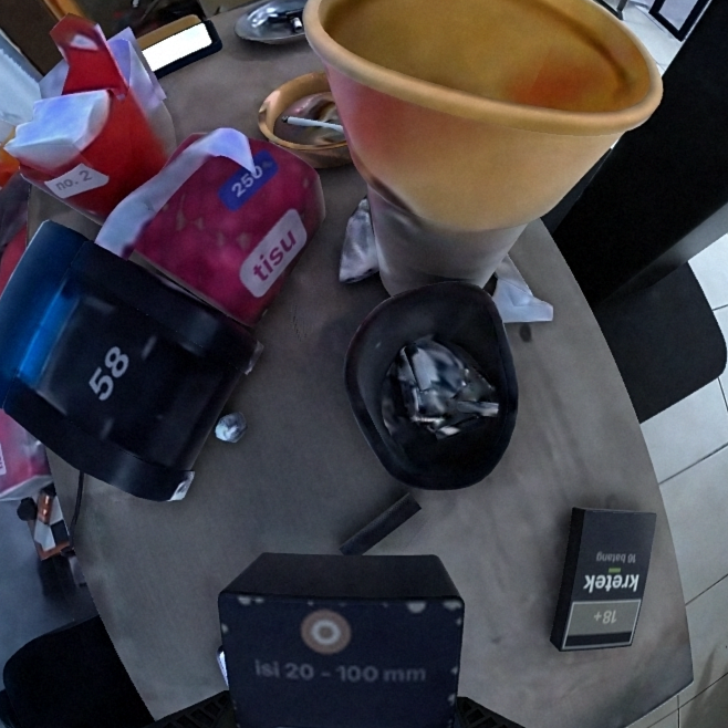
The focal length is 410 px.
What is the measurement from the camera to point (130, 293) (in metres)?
0.183

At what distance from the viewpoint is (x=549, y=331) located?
237mm

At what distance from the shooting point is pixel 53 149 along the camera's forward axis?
0.176m

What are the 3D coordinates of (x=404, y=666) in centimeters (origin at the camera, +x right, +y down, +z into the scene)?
(0.9, 6.9, 7.5)

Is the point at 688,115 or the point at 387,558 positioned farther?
the point at 688,115

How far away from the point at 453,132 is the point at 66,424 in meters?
0.209

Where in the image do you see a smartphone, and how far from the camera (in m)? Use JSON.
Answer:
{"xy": [203, 40], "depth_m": 0.322}

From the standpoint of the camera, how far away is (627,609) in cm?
17.5

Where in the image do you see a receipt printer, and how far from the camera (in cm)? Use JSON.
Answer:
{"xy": [125, 405], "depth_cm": 18.2}

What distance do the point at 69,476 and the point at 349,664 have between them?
0.856 feet

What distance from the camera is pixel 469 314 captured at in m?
0.199

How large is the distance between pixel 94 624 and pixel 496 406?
46.3 centimetres

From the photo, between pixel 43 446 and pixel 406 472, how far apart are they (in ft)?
1.734

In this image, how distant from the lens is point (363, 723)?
0.236ft

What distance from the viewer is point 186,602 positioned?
20.7 cm

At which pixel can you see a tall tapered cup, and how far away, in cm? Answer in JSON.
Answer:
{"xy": [466, 163], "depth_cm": 9.2}

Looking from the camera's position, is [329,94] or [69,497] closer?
[69,497]

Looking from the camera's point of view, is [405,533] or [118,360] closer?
[118,360]

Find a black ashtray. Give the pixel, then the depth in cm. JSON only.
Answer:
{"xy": [459, 318], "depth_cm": 20.2}

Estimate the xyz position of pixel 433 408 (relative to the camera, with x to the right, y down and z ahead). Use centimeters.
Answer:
(3.6, 2.3, 20.7)

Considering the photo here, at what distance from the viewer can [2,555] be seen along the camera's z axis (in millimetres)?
387
